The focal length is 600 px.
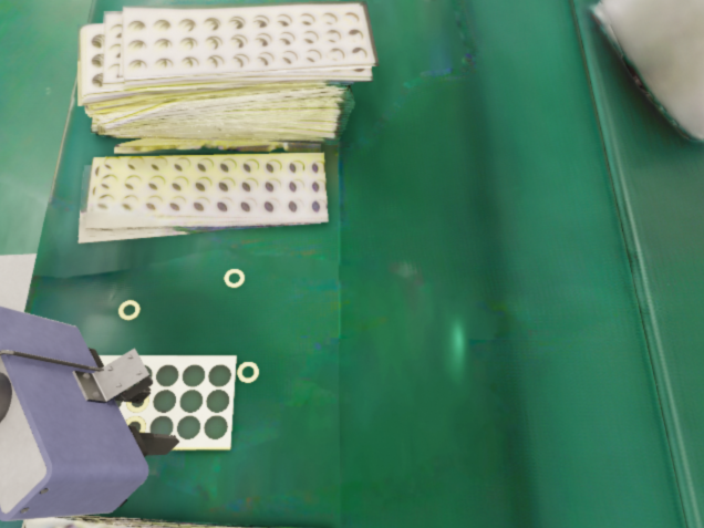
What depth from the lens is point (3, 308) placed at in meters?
0.425

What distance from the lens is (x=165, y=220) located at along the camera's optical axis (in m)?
0.738

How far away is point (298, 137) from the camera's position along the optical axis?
2.463 feet

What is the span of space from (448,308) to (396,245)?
103 millimetres

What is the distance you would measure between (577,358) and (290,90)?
0.461m

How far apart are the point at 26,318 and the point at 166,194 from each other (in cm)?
34.1

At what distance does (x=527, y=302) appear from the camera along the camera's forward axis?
739mm

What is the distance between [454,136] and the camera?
83.1 cm

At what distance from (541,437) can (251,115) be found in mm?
502

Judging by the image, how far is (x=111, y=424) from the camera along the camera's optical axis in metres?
0.420

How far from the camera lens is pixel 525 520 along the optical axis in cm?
63.7

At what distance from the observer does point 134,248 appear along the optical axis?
72.9cm

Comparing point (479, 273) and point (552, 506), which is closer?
point (552, 506)

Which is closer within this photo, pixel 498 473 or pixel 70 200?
pixel 498 473

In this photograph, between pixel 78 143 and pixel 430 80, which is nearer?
pixel 78 143

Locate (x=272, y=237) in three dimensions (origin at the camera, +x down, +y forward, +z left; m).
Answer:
(-0.033, 0.748, 0.098)

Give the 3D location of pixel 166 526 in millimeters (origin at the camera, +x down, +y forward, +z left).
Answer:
(253, 580, 179)
